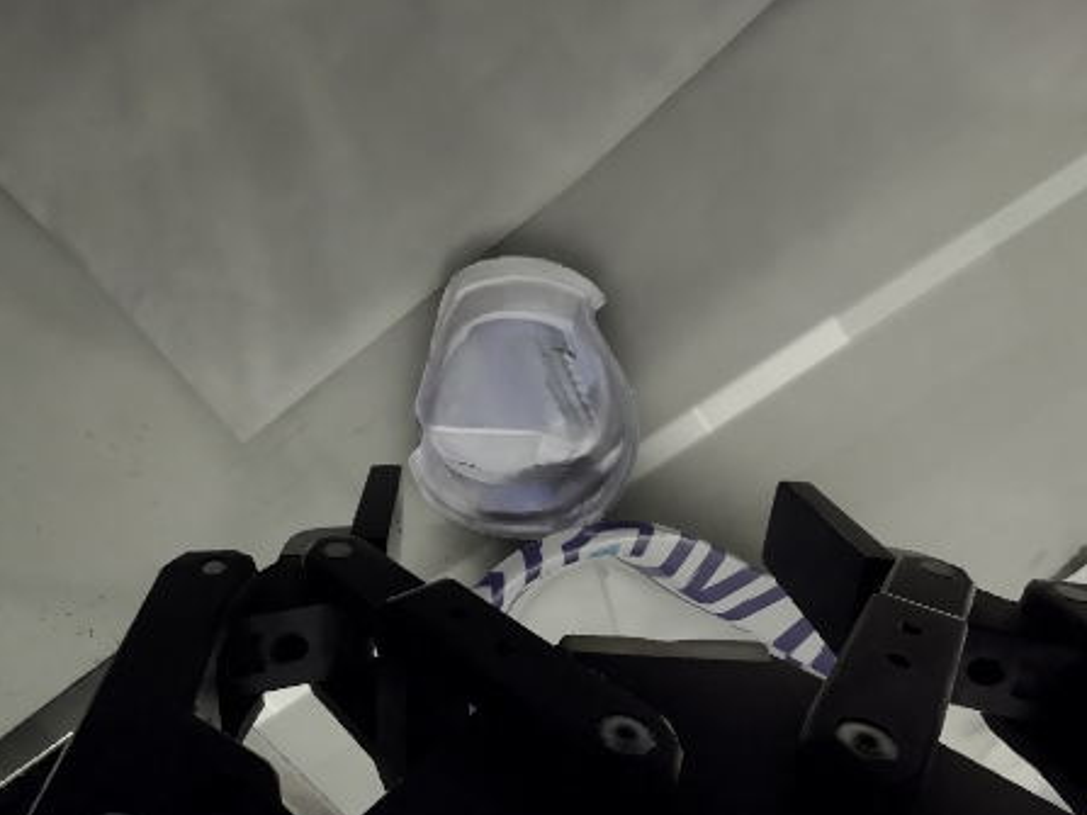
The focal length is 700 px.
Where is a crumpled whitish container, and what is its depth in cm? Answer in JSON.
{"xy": [526, 307], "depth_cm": 21.9}
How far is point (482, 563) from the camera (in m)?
0.256
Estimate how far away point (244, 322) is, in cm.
23.0
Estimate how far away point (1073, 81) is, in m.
0.192
